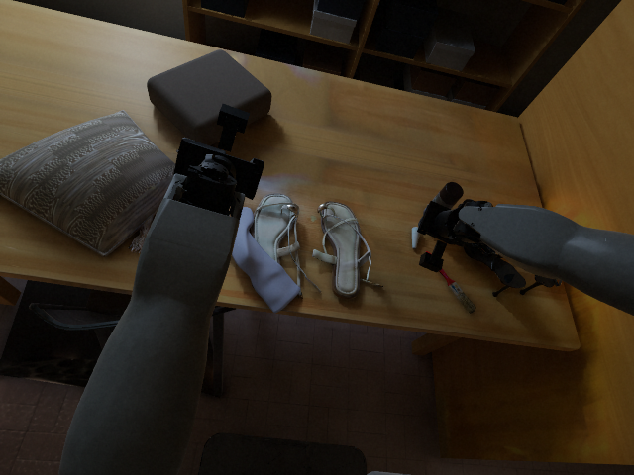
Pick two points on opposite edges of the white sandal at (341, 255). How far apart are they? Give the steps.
Physical size ≈ 22.8 cm
Edge pixels: (319, 205), (358, 292)
Size in the image = sqrt((358 - 319)^2 + (292 - 205)^2) = 95 px
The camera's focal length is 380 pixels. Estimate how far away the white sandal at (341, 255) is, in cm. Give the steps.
Distance from the camera = focal length * physical size / size in the image = 380 * 22.8 / 95 = 91.2 cm
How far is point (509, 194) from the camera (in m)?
1.13
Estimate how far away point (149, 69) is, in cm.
106.5
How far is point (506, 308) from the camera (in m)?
0.94
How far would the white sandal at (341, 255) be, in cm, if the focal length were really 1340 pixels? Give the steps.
Distance from the camera = focal length * physical size / size in the image = 1340 * 22.8 / 95 = 321.6 cm
